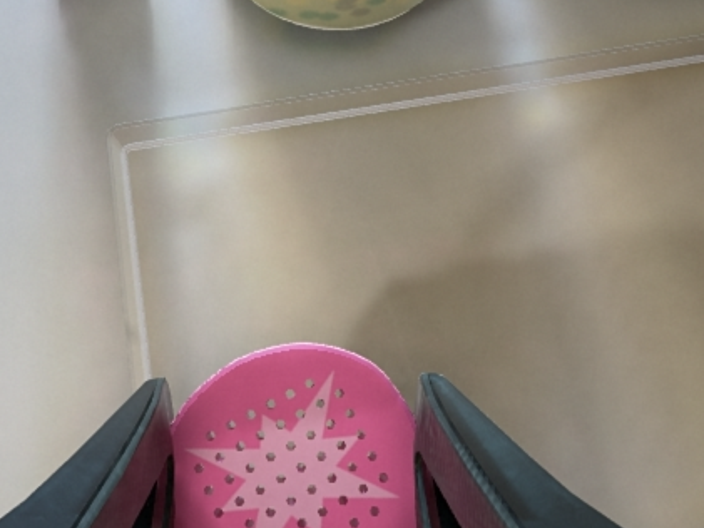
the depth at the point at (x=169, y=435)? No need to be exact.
9 cm
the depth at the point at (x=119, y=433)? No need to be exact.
8 cm
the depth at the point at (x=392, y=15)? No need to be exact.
15 cm
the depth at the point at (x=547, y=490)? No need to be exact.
7 cm
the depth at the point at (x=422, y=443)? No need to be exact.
9 cm
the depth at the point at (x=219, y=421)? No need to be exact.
9 cm
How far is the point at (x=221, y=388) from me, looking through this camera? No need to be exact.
10 cm
